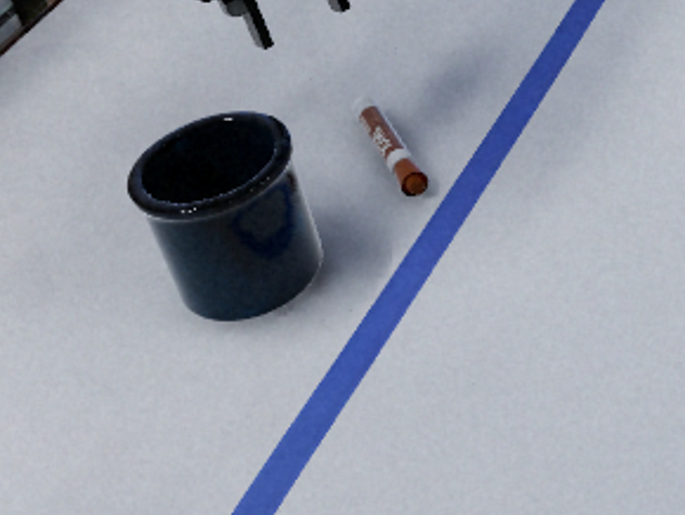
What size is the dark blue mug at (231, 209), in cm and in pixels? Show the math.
Physical span ≈ 13.1 cm
Edge pixels: (188, 123), (280, 306)
Span in pixels = √((280 − 188)² + (306 − 123)²) = 205 px
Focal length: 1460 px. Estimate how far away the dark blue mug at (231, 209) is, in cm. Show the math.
Depth = focal length × physical span / span in pixels = 1460 × 13.1 / 205 = 93.3 cm
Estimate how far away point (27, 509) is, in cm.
81.2
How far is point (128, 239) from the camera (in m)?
1.005
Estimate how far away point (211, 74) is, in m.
1.168
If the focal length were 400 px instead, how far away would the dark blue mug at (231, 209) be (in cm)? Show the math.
Depth = focal length × physical span / span in pixels = 400 × 13.1 / 205 = 25.6 cm
